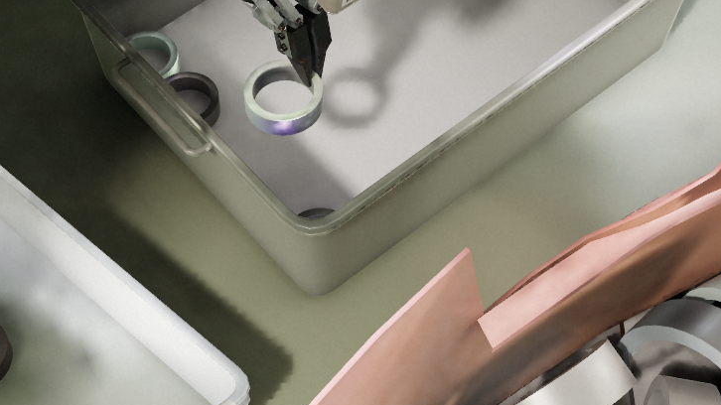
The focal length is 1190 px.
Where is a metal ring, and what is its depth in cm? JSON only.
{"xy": [282, 128], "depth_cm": 78.4}
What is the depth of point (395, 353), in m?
0.276
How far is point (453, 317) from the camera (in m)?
0.304
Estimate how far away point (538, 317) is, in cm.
32.9
